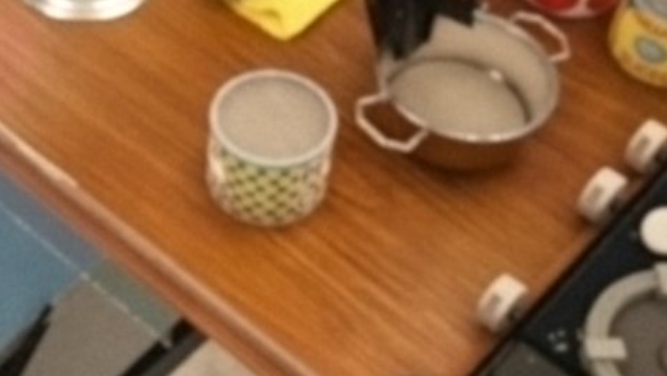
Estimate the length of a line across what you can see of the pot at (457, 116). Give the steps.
Physical size ≈ 9.8 cm
Edge pixels: (377, 51), (550, 112)
Size in pixels = √((550 − 377)² + (112 − 51)²) = 183 px
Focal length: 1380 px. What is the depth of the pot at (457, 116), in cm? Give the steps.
Distance = focal length × physical size ÷ size in pixels = 1380 × 9.8 ÷ 183 = 73.9 cm
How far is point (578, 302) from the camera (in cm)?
67.8
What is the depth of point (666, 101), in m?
0.800
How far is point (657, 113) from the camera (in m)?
0.794
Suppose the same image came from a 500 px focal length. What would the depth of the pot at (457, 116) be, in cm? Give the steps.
Distance = focal length × physical size ÷ size in pixels = 500 × 9.8 ÷ 183 = 26.8 cm
